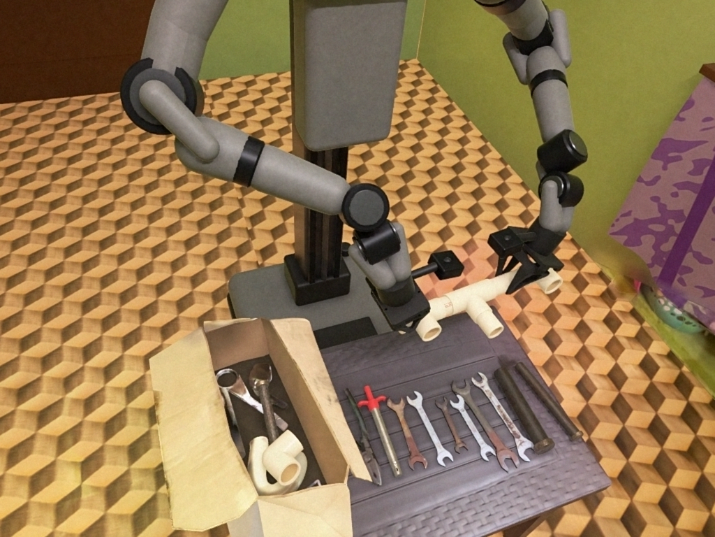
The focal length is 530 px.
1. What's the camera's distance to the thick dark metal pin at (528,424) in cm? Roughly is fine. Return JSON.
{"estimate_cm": 98}
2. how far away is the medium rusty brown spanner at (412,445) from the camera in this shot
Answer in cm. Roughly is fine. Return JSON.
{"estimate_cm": 96}
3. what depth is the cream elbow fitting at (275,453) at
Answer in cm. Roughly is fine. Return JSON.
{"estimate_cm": 79}
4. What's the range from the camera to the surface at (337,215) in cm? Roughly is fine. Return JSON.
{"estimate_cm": 127}
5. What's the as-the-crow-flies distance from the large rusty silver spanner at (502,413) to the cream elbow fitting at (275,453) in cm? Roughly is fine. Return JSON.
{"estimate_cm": 46}
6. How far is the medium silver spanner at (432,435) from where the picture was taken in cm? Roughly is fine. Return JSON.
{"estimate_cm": 98}
